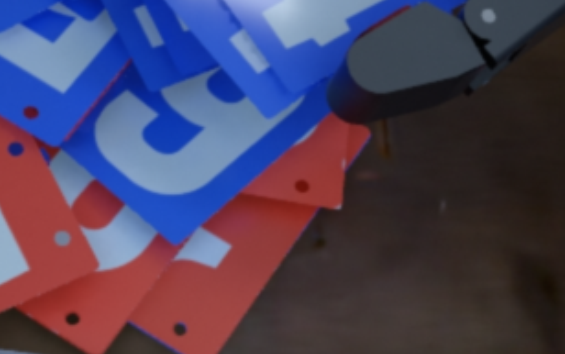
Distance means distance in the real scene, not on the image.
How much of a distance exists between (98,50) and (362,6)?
0.114 m

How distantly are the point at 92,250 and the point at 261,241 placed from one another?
7.5 centimetres

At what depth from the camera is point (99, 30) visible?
0.746 metres

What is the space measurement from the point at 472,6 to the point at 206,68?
4.77 inches

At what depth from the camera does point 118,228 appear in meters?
0.722

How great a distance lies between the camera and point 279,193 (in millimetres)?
738

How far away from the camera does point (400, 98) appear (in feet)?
2.311

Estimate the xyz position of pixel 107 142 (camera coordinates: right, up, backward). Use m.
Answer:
(-0.074, 0.015, -0.734)

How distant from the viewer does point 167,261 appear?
718 mm

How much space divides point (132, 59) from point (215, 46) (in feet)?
0.147

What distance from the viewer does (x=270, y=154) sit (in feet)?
2.447

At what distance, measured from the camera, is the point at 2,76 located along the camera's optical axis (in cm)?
72.3

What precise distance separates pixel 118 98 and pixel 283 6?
82mm

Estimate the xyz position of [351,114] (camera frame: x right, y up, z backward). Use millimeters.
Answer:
(28, 26, -716)

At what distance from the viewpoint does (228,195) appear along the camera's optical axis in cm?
73.1

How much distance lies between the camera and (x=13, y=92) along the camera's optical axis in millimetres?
720

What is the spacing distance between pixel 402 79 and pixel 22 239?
164 millimetres

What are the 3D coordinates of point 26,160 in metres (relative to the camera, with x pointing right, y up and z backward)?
(-0.104, 0.007, -0.710)
